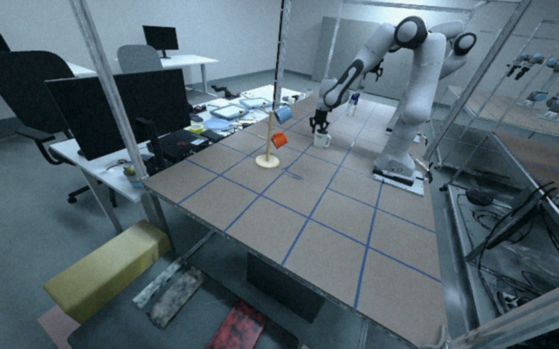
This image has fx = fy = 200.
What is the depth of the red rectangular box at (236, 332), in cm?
79.5
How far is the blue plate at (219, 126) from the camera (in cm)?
153.8
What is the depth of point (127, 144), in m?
0.776
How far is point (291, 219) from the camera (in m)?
0.814
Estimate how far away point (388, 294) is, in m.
0.617
